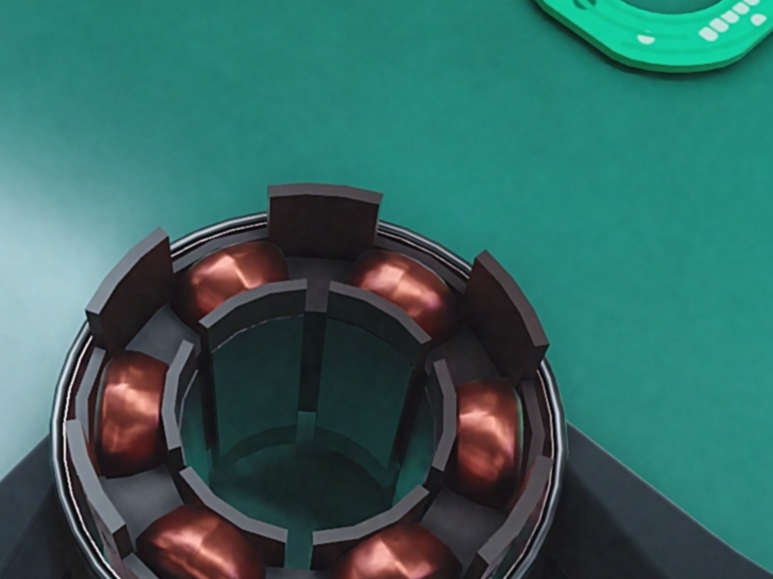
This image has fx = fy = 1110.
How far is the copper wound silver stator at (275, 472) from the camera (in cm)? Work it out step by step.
Physical size ≈ 4.5 cm
Opposite edges: (76, 548), (551, 368)
Apparent size = √((551 − 76)² + (548 − 368)²) = 508 px
Depth = focal length × physical size ÷ apparent size = 1110 × 4.5 ÷ 508 = 9.8 cm
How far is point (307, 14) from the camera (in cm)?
17.5
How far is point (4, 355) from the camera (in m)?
0.147
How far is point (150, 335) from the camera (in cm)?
10.5
